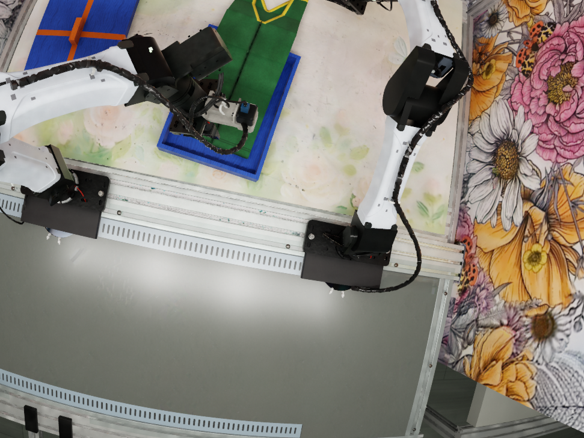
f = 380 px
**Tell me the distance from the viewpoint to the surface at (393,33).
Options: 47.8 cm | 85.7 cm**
85.7 cm

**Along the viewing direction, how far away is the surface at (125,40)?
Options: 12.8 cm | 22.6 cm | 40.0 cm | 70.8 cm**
40.0 cm

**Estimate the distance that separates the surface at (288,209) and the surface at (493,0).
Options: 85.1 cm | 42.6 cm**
85.1 cm

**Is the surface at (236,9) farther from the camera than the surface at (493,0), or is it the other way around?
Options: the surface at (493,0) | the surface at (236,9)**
the surface at (493,0)

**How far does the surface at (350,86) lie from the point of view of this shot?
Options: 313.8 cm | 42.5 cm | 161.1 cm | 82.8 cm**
82.8 cm

